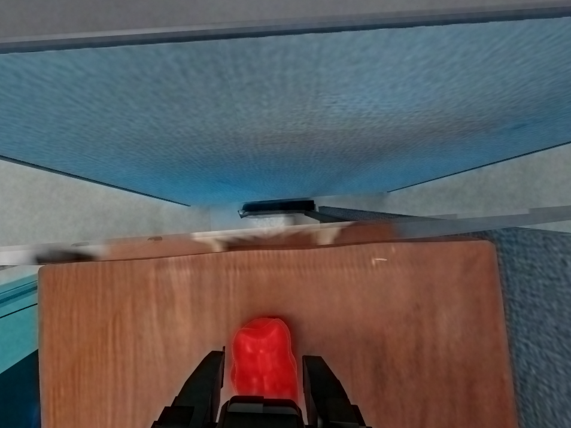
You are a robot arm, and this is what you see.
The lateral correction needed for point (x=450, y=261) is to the right.
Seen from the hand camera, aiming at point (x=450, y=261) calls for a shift up.
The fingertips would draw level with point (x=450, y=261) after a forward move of 47 mm.
